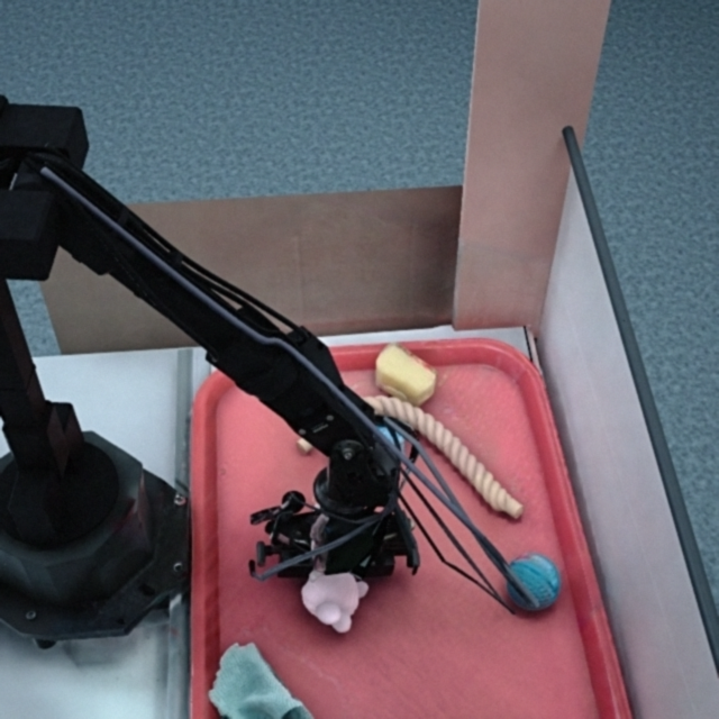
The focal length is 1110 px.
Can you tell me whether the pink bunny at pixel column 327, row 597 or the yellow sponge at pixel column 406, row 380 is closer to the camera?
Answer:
The pink bunny, it seems.
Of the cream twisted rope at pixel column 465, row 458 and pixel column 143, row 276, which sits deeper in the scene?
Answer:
The cream twisted rope at pixel column 465, row 458, I'd say.
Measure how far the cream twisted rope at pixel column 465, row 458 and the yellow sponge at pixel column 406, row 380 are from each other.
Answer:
It comes to 8.8 cm.
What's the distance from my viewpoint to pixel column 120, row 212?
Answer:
Roughly 57.3 cm.
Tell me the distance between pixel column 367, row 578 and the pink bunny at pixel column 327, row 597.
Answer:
Straight line: 4.3 cm.
